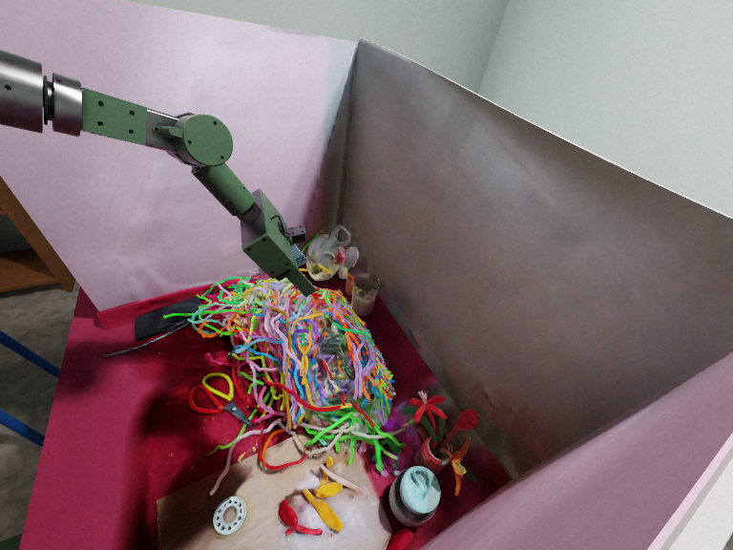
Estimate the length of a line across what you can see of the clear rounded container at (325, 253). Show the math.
True size ≈ 17.5 cm
Edge pixels: (314, 279), (337, 225)
Size in the image = √((337 - 314)² + (279 - 225)²) = 59 px
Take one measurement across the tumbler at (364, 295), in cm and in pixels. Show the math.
True size ≈ 12.4 cm
Edge pixels: (363, 315), (367, 272)
Size in the image = √((367 - 363)² + (315 - 272)²) = 43 px
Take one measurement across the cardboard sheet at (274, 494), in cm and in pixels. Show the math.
True size ≈ 37.0 cm
Edge pixels: (169, 494), (377, 494)
Size in the image = 377 - 169 = 208 px
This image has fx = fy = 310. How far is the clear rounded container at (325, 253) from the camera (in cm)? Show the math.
Depth = focal length · true size / size in the image = 310 · 17.5 / 59 = 91.9 cm
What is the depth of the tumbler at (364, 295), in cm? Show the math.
Depth = focal length · true size / size in the image = 310 · 12.4 / 43 = 89.4 cm
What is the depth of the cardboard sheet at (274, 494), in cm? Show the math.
Depth = focal length · true size / size in the image = 310 · 37.0 / 208 = 55.1 cm
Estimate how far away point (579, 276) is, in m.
0.408
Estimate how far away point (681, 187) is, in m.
1.380
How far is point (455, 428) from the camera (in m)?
0.543
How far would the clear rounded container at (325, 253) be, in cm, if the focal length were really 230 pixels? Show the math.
Depth = focal length · true size / size in the image = 230 · 17.5 / 59 = 68.2 cm
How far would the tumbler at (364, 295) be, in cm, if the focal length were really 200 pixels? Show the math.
Depth = focal length · true size / size in the image = 200 · 12.4 / 43 = 57.7 cm
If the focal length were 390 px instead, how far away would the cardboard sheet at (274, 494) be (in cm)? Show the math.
Depth = focal length · true size / size in the image = 390 · 37.0 / 208 = 69.4 cm
